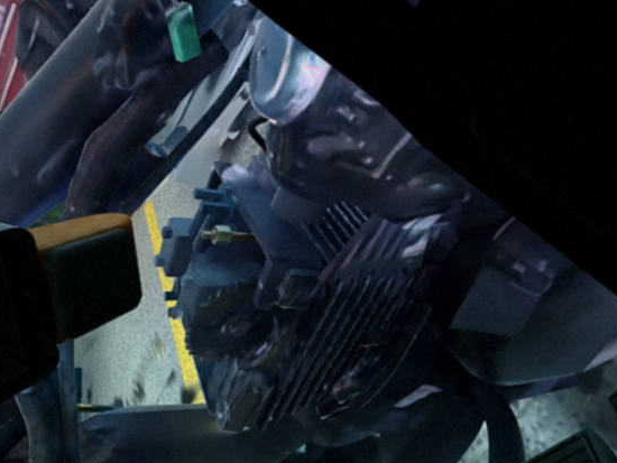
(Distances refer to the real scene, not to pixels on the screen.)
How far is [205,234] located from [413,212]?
0.135m

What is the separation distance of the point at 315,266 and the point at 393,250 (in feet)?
0.196

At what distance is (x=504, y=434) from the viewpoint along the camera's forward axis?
0.280 meters

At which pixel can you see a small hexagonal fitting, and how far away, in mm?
(215, 234), 271 mm

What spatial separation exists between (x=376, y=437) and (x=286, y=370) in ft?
1.213

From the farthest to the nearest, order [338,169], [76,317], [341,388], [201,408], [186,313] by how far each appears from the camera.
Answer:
[201,408] > [341,388] > [186,313] > [338,169] > [76,317]

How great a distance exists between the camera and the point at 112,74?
0.608ft

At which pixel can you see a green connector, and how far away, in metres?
[184, 24], 0.169 metres

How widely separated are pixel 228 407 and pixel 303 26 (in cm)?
31.2

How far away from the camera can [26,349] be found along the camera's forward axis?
0.332ft

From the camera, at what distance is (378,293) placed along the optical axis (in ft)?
0.927

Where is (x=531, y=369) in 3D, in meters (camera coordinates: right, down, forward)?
(0.178, 0.110, 0.338)

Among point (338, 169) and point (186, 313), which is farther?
point (186, 313)

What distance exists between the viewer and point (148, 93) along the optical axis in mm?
189

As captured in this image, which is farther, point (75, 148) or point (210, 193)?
point (210, 193)

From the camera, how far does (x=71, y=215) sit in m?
0.203

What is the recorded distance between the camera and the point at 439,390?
38.5 centimetres

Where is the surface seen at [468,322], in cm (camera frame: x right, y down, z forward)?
(9.9, 5.6, 26.0)

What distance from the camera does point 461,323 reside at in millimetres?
260
